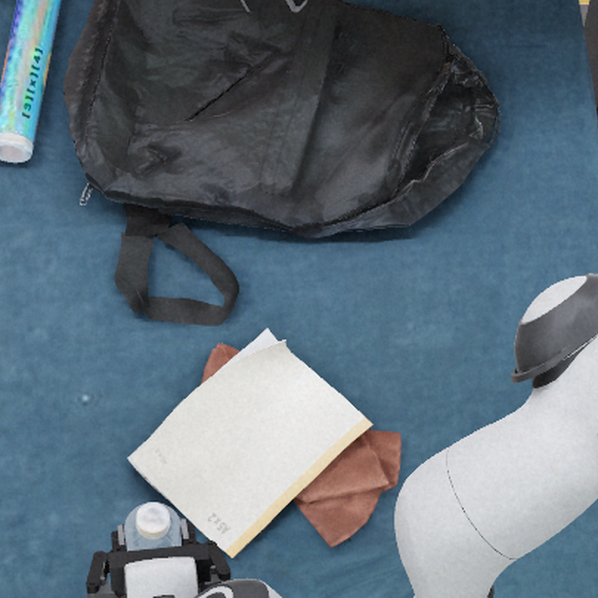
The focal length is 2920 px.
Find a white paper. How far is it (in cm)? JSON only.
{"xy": [232, 423], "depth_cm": 296.2}
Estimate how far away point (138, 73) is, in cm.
312.8
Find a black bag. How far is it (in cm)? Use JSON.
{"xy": [211, 141], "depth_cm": 307.9}
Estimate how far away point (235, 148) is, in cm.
307.4
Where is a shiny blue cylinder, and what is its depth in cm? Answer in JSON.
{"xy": [12, 145], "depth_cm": 308.9}
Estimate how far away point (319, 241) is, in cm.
309.3
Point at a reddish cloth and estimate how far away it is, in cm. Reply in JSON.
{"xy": [344, 499], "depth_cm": 295.2}
